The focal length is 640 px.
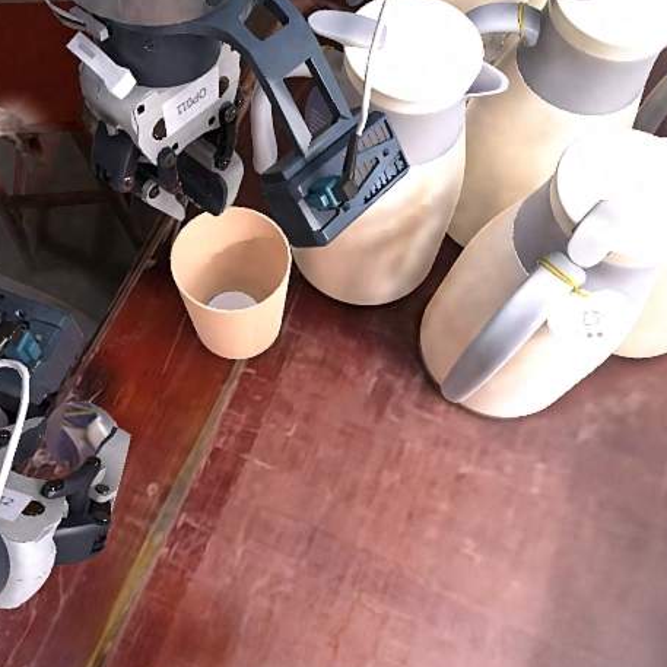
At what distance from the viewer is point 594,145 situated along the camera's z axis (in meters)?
0.394

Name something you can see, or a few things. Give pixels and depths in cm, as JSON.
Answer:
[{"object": "light orange cup", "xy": [218, 257], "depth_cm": 56.0}, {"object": "pitcher", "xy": [534, 349], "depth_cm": 46.1}, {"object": "red stool", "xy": [19, 88], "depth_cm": 99.5}]

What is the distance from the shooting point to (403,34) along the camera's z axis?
416 mm

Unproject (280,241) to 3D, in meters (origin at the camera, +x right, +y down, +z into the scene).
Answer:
(-0.042, -0.073, 0.507)

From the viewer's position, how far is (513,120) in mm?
509

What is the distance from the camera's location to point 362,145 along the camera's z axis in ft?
0.944

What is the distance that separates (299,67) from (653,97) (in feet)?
0.973

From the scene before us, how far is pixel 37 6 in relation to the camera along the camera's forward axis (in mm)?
1062

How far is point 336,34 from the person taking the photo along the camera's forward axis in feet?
1.324

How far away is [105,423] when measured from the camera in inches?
15.40

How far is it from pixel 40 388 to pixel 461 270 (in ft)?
1.072

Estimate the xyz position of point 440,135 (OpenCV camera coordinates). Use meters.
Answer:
(0.071, -0.134, 0.438)

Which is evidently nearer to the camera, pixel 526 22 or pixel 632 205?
pixel 632 205

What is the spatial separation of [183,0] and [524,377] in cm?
36.2

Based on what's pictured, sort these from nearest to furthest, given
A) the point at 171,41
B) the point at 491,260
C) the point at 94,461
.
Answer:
the point at 171,41 < the point at 94,461 < the point at 491,260

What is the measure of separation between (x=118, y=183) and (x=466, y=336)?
29.1 cm

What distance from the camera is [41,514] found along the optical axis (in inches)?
11.67

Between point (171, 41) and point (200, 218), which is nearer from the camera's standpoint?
point (171, 41)
